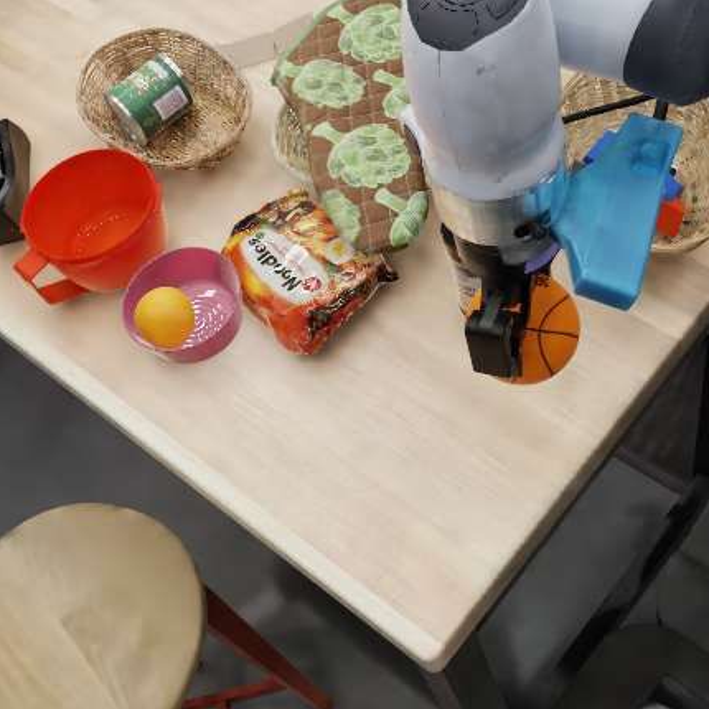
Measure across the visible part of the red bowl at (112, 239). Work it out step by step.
Real size ≈ 14.3 cm
Edges: (26, 237), (163, 206)
Size in the image = √((163 − 26)² + (237 − 206)²) = 140 px
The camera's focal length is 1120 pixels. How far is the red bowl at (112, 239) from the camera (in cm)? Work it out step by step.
Distance from the camera = focal length × real size ÷ size in the image = 1120 × 14.3 ÷ 140 = 114.4 cm
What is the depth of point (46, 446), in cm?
229.5
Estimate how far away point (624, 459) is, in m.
2.02
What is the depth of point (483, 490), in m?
0.96
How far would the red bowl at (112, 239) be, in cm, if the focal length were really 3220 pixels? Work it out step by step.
Distance from the camera = focal length × real size ÷ size in the image = 3220 × 14.3 ÷ 140 = 328.9 cm
